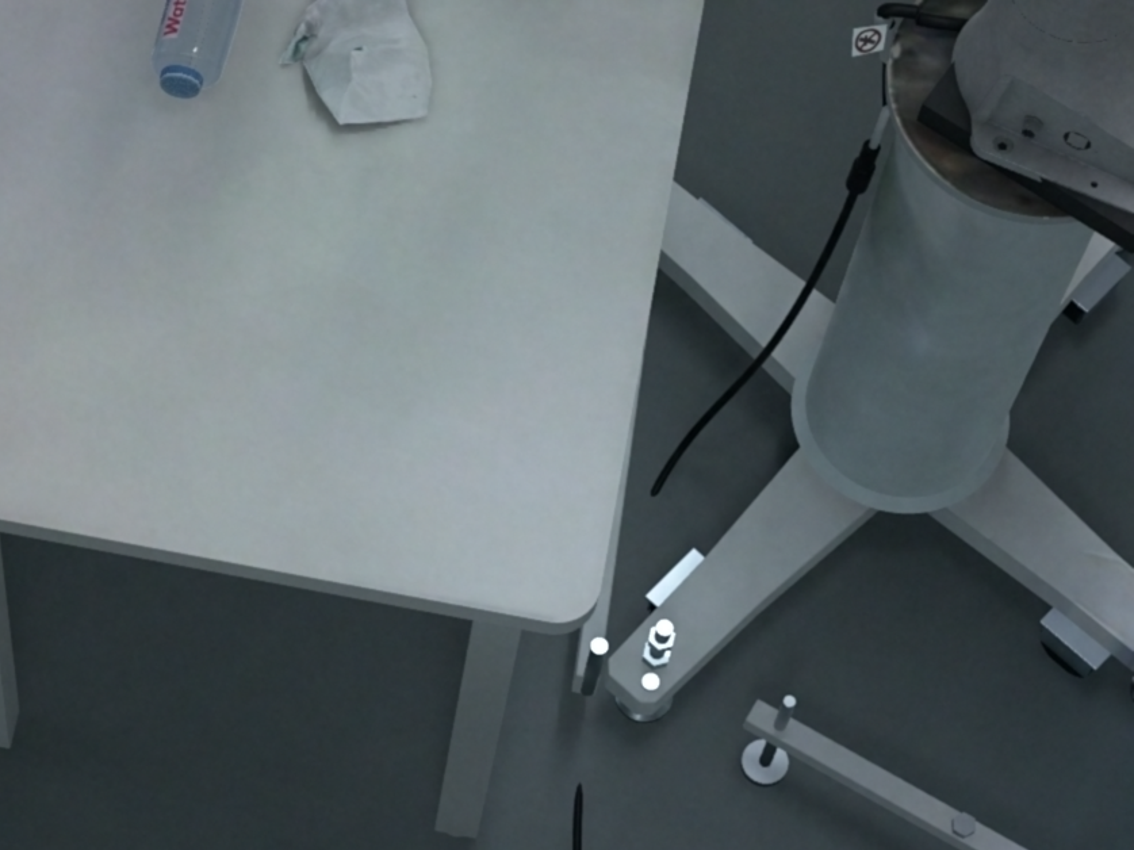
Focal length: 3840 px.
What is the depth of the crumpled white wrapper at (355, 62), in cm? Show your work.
Physical size ≈ 11.9 cm
Endpoints: (278, 62), (428, 62)
Apparent size = 428 − 278 = 150 px
Depth = focal length × physical size ÷ apparent size = 3840 × 11.9 ÷ 150 = 304.6 cm
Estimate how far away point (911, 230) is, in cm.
320.5
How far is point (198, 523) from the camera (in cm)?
287.6
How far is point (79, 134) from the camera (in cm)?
300.0
